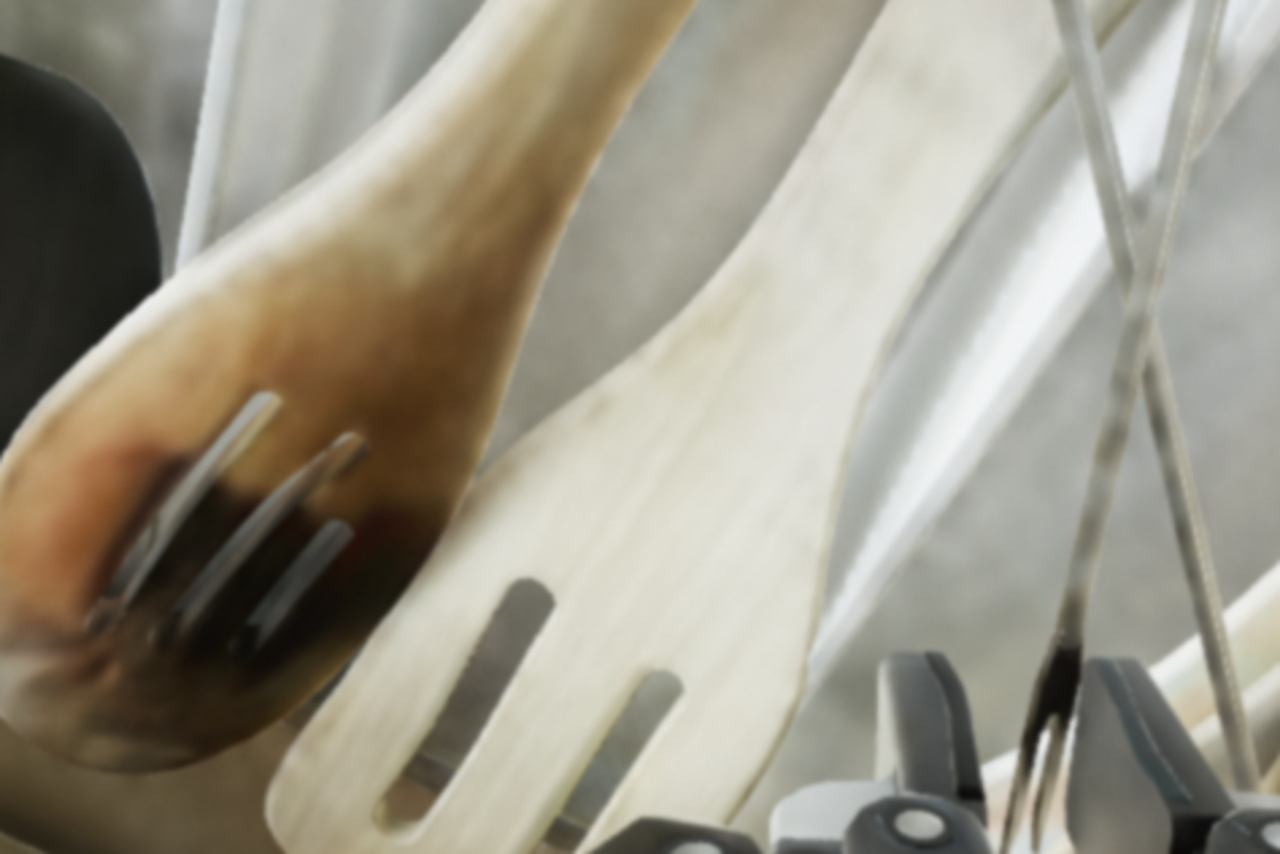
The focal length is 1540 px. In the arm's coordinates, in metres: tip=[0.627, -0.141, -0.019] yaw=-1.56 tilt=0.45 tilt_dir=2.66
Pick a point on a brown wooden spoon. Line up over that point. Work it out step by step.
Brown wooden spoon: pixel (303, 293)
Where the gripper would land: (1052, 414)
Gap right in the image ~ -0.088 m
Gap up in the image ~ 0.032 m
Image right, in the arm's axes = (cos(yaw), sin(yaw)) = (cos(-1.56), sin(-1.56)) = (0.011, -1.000)
Image up, in the arm's axes = (-sin(yaw), cos(yaw)) = (1.000, 0.011)
Move = gap right * image right + gap up * image up = -0.088 * (0.011, -1.000) + 0.032 * (1.000, 0.011) = (0.031, 0.088) m
New position = tip + move = (0.627, -0.141) + (0.031, 0.088) = (0.658, -0.053) m
Length of the move = sqrt(0.031**2 + 0.088**2) = 0.093 m
Already lined up (within 0.02 m)? 0.093 >= 0.02, so no
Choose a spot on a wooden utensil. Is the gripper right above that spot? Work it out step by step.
Wooden utensil: pixel (652, 528)
Where the gripper would land: (1052, 414)
Gap right in the image ~ -0.048 m
Gap up in the image ~ 0.000 m
Image right, in the arm's axes = (cos(yaw), sin(yaw)) = (cos(-1.56), sin(-1.56)) = (0.011, -1.000)
Image up, in the arm's axes = (-sin(yaw), cos(yaw)) = (1.000, 0.011)
Move = gap right * image right + gap up * image up = -0.048 * (0.011, -1.000) + 0.000 * (1.000, 0.011) = (-0.001, 0.048) m
New position = tip + move = (0.627, -0.141) + (-0.001, 0.048) = (0.626, -0.093) m
Length of the move = sqrt((-0.001)**2 + 0.048**2) = 0.048 m
Lined up (within 0.02 m)? 0.048 >= 0.02, so no
